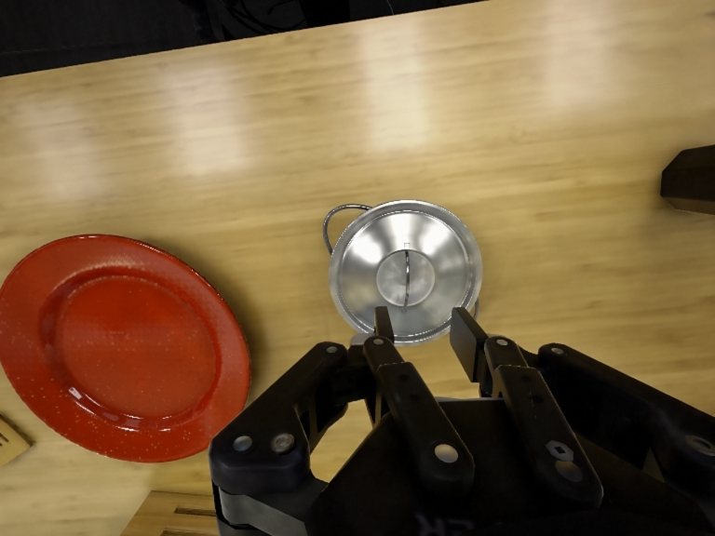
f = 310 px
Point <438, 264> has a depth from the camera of 24 cm.
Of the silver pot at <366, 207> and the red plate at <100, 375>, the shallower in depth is the silver pot.
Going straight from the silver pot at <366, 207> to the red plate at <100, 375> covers 35 cm.
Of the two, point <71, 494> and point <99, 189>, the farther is point <71, 494>.
